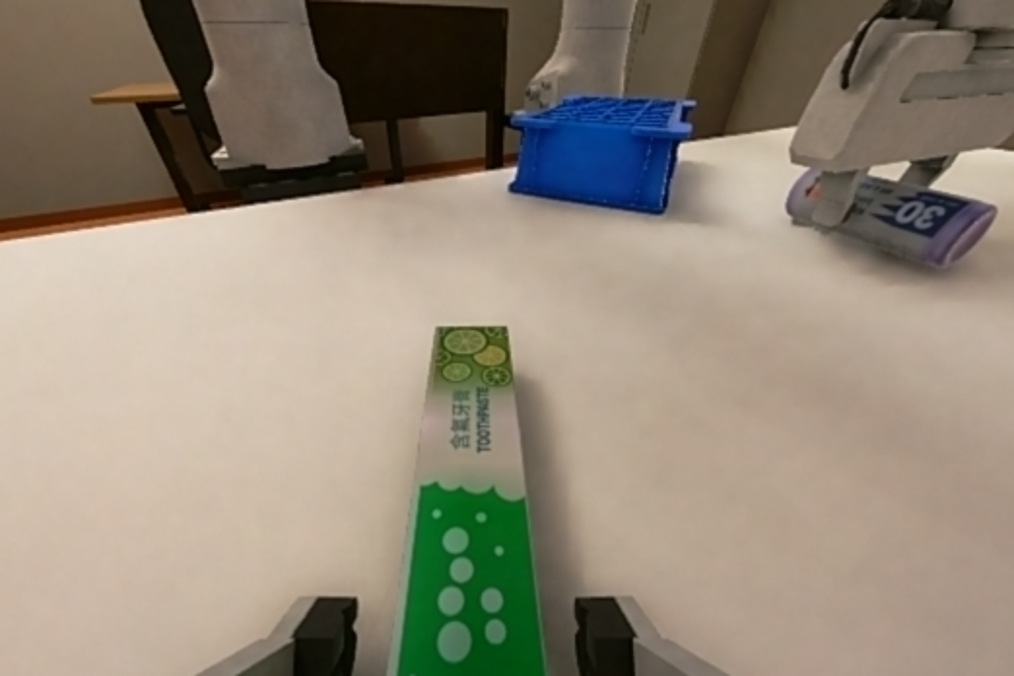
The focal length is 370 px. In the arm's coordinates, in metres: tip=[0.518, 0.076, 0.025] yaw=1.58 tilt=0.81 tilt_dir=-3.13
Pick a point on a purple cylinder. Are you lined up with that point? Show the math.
Purple cylinder: pixel (888, 220)
Spot straight below the gripper: (467, 635)
Error right in the image ~ 0.311 m
Error up in the image ~ 0.229 m
Image right, in the arm's axes = (cos(yaw), sin(yaw)) = (cos(1.58), sin(1.58)) = (-0.009, 1.000)
Image up, in the arm's axes = (-sin(yaw), cos(yaw)) = (-1.000, -0.009)
Move = error right * image right + error up * image up = 0.311 * (-0.009, 1.000) + 0.229 * (-1.000, -0.009) = (-0.232, 0.309) m
New position = tip + move = (0.518, 0.076) + (-0.232, 0.309) = (0.286, 0.385) m
Length of the move = sqrt((-0.232)**2 + 0.309**2) = 0.386 m
Lined up (within 0.02 m)? 0.386 >= 0.02, so no
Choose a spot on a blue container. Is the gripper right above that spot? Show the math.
Blue container: pixel (630, 164)
Spot straight below the gripper: (467, 635)
Error right in the image ~ 0.150 m
Error up in the image ~ 0.332 m
Image right, in the arm's axes = (cos(yaw), sin(yaw)) = (cos(1.58), sin(1.58)) = (-0.009, 1.000)
Image up, in the arm's axes = (-sin(yaw), cos(yaw)) = (-1.000, -0.009)
Move = error right * image right + error up * image up = 0.150 * (-0.009, 1.000) + 0.332 * (-1.000, -0.009) = (-0.333, 0.147) m
New position = tip + move = (0.518, 0.076) + (-0.333, 0.147) = (0.185, 0.223) m
Length of the move = sqrt((-0.333)**2 + 0.147**2) = 0.364 m
Lined up (within 0.02 m)? 0.364 >= 0.02, so no
